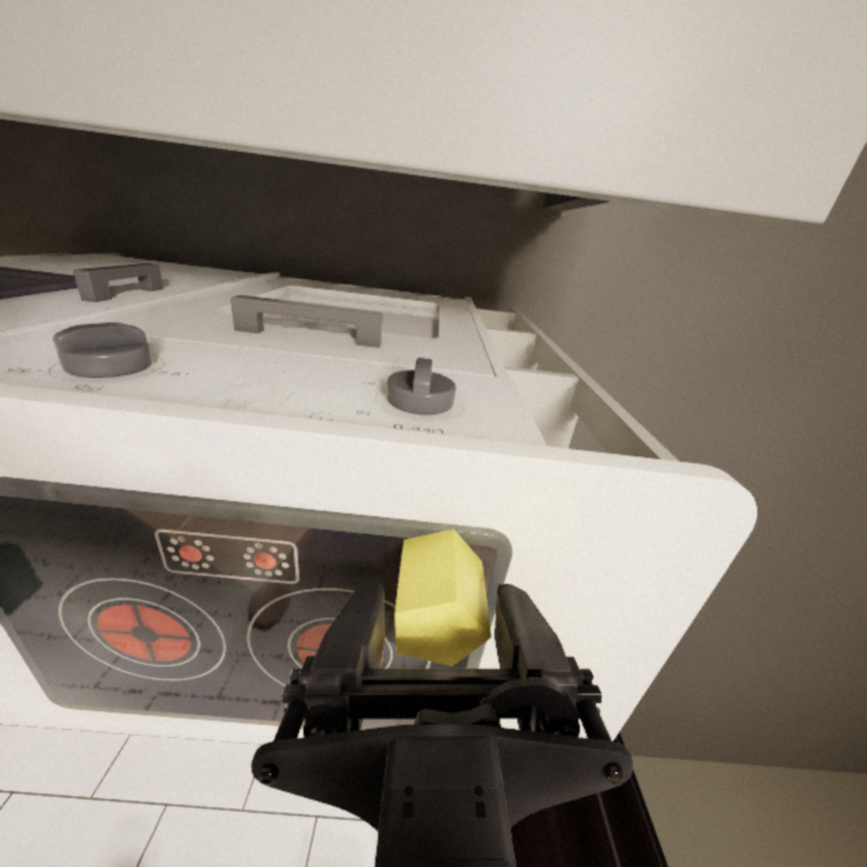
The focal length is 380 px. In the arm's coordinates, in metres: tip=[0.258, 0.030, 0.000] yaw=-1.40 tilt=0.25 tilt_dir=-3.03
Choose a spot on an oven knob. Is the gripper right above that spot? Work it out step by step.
Oven knob: pixel (110, 343)
Going straight down, the gripper lands at: (439, 559)
Gap right in the picture ≈ -0.181 m
Gap up in the picture ≈ 0.087 m
Picture right, in the arm's axes = (cos(yaw), sin(yaw)) = (cos(-1.40), sin(-1.40)) = (0.170, -0.985)
Picture up, in the arm's axes = (-sin(yaw), cos(yaw)) = (0.985, 0.170)
Move = gap right × picture right + gap up × picture up = -0.181 × (0.170, -0.985) + 0.087 × (0.985, 0.170) = (0.055, 0.193) m
Goal = tip + move = (0.258, 0.030) + (0.055, 0.193) = (0.313, 0.223) m
Length of the move = √(0.055² + 0.193²) = 0.201 m
Lined up (within 0.02 m)? 0.201 ≥ 0.02, so no
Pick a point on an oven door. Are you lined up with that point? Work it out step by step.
Oven door: pixel (439, 335)
Going straight down, the gripper lands at: (439, 559)
Gap right in the picture ≈ -0.002 m
Gap up in the picture ≈ 0.053 m
Picture right, in the arm's axes = (cos(yaw), sin(yaw)) = (cos(-1.40), sin(-1.40)) = (0.170, -0.985)
Picture up, in the arm's axes = (-sin(yaw), cos(yaw)) = (0.985, 0.170)
Move = gap right × picture right + gap up × picture up = -0.002 × (0.170, -0.985) + 0.053 × (0.985, 0.170) = (0.052, 0.011) m
Goal = tip + move = (0.258, 0.030) + (0.052, 0.011) = (0.310, 0.041) m
Length of the move = √(0.052² + 0.011²) = 0.053 m
Lined up (within 0.02 m)? 0.053 ≥ 0.02, so no
